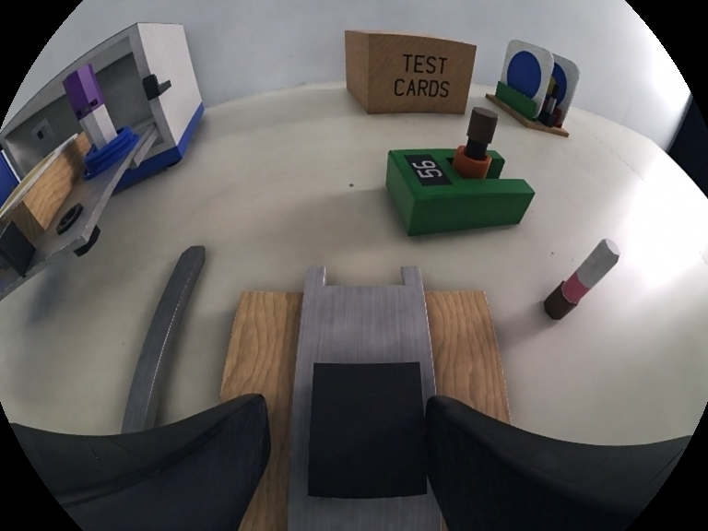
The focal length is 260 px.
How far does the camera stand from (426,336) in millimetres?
102

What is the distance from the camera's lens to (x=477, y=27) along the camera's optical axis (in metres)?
0.34

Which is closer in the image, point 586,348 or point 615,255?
point 615,255

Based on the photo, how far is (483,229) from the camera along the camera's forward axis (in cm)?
16.4

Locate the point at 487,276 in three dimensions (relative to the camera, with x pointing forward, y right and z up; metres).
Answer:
(0.141, 0.079, -0.006)

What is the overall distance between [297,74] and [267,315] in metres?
0.47

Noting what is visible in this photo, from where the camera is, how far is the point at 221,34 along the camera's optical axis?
0.911 ft

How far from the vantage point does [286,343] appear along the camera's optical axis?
0.344ft

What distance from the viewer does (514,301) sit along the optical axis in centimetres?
13.0

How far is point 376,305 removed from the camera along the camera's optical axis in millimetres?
111

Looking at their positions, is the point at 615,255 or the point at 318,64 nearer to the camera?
the point at 615,255

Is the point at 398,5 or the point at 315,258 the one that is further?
the point at 398,5

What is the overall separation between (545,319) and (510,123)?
1.070 ft

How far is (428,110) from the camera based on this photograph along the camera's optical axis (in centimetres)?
28.9

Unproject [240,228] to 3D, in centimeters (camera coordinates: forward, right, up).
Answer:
(16.8, -7.9, 2.6)

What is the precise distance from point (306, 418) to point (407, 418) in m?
0.04

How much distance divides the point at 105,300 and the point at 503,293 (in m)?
0.27
